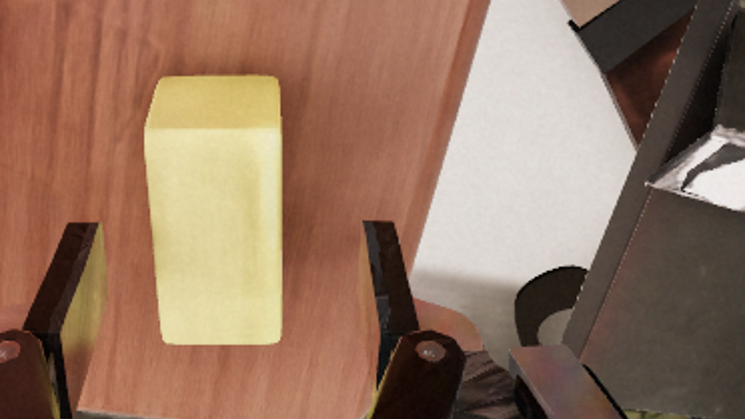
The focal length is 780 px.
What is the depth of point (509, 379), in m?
0.134
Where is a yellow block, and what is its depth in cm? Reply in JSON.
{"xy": [231, 153], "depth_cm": 16.8}
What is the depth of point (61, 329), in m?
0.140
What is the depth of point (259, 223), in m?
0.176
